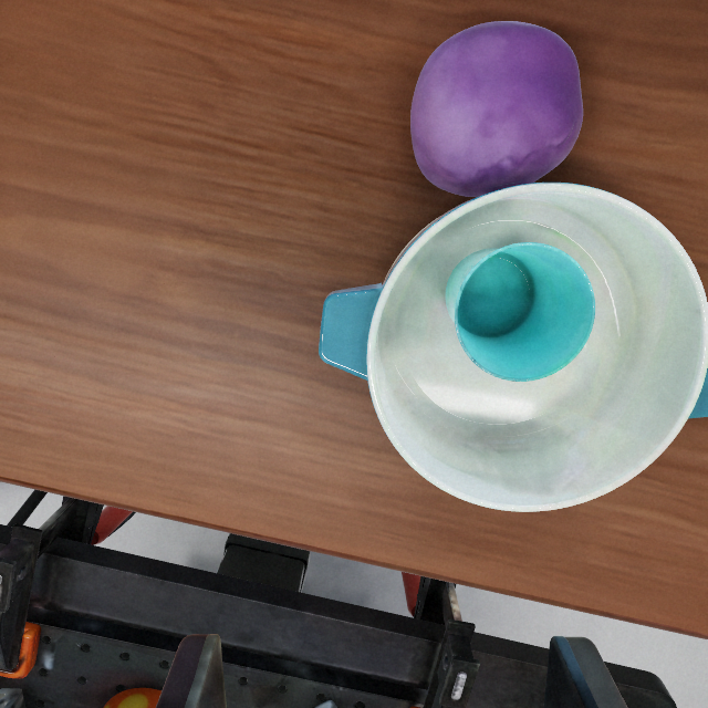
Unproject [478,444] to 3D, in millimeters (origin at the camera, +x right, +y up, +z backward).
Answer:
(60, -43, -274)

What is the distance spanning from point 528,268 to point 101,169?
0.197m

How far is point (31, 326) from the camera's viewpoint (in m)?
0.278

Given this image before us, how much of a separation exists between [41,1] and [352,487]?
0.850 ft

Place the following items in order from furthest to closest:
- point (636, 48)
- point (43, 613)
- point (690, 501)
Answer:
1. point (43, 613)
2. point (690, 501)
3. point (636, 48)

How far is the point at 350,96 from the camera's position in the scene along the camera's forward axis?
0.812 feet

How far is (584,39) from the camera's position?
238 millimetres

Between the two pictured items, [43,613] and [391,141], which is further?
[43,613]

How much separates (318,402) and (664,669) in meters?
1.302

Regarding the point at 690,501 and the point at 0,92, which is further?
the point at 690,501

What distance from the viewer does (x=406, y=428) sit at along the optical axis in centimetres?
24.4

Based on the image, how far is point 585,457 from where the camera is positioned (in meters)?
0.244

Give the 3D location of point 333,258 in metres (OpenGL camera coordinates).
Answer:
(-0.009, 0.044, -0.264)

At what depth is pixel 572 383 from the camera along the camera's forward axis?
0.885 feet

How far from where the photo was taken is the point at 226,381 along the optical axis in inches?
11.03

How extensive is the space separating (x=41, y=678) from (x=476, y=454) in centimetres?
32.2

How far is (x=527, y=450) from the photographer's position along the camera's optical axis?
0.880 ft

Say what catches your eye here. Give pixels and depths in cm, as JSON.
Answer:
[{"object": "turquoise cup", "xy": [522, 308], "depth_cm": 26.0}, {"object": "purple lumpy ball", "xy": [521, 96], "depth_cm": 19.2}]
